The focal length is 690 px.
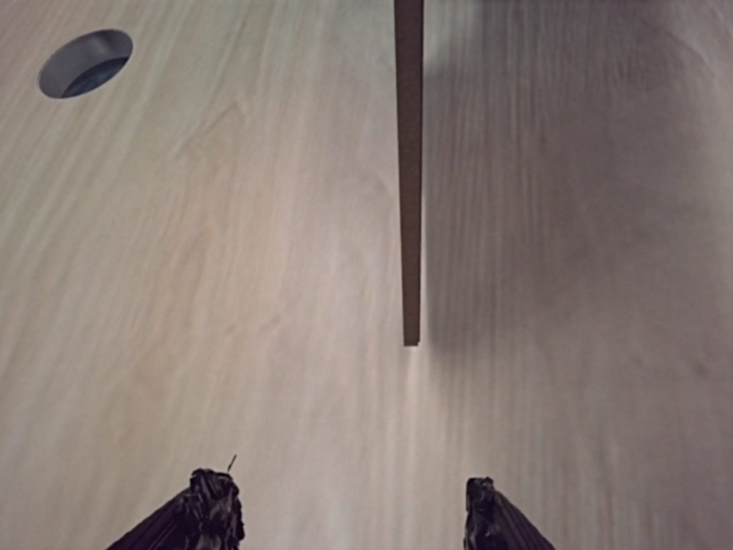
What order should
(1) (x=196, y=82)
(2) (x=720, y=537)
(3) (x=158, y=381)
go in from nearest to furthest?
(2) (x=720, y=537) < (3) (x=158, y=381) < (1) (x=196, y=82)

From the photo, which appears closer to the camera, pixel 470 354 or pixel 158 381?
pixel 470 354

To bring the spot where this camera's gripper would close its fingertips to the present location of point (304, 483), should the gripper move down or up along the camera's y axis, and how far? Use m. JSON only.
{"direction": "down", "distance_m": 0.022}

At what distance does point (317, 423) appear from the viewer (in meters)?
0.193

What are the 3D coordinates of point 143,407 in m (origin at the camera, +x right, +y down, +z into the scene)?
(-0.068, 0.041, 0.210)

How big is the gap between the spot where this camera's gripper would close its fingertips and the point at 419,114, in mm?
62

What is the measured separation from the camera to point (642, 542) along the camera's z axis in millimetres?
156

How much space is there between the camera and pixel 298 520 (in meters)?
0.178

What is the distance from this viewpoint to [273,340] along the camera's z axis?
0.212m

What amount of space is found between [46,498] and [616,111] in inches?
8.53

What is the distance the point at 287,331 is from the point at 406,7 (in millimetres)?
134

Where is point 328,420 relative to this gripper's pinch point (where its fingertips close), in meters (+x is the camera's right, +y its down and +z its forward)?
(-0.008, 0.007, 0.096)

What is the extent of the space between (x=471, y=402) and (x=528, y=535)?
0.110 meters

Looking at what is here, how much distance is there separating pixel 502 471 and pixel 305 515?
52 millimetres

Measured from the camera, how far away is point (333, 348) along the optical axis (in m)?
0.205

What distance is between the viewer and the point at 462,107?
25.0cm

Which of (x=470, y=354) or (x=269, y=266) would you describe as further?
(x=269, y=266)

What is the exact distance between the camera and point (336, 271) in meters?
0.221

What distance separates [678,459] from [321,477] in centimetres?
8.9

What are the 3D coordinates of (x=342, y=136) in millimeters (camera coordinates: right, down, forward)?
(-9, -52, 257)

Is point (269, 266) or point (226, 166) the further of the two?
point (226, 166)

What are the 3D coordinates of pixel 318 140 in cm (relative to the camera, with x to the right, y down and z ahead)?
(-1.8, -5.1, 25.9)

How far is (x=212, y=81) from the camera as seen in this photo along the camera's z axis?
296 mm

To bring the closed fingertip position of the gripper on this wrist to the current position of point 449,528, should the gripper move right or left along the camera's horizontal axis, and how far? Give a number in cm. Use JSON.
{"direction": "right", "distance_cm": 2.3}

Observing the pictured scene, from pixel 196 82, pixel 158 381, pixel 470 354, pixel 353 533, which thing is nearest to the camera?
pixel 353 533

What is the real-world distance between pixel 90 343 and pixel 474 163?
0.143m

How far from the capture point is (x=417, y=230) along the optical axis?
0.134 m
